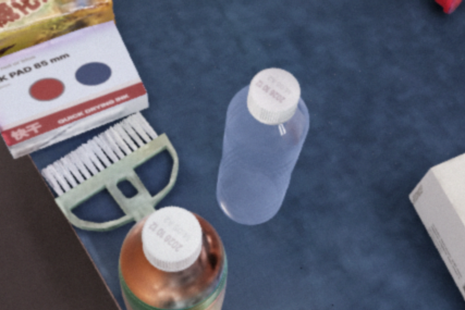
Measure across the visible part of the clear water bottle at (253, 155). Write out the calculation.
Actual span ≈ 5.3 cm
Edge pixels: (222, 148), (295, 166)
Span in the image = √((295 − 222)² + (166 − 148)²) = 75 px
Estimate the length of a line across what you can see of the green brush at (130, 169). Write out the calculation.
Actual span ≈ 10.8 cm
Edge pixels: (62, 211), (171, 144)
Span in the image = √((171 − 62)² + (211 − 144)²) = 128 px
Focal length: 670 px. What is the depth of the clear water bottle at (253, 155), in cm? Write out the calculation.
Depth = focal length × actual span ÷ span in the image = 670 × 5.3 ÷ 75 = 47.3 cm
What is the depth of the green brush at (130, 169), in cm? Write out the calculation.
Depth = focal length × actual span ÷ span in the image = 670 × 10.8 ÷ 128 = 56.5 cm
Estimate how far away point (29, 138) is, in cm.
55.7
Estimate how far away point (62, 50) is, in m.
0.590
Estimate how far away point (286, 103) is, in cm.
40.8
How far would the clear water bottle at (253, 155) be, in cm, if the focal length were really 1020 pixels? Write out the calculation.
Depth = focal length × actual span ÷ span in the image = 1020 × 5.3 ÷ 75 = 72.1 cm
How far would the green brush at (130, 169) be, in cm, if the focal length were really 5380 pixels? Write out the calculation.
Depth = focal length × actual span ÷ span in the image = 5380 × 10.8 ÷ 128 = 453.9 cm
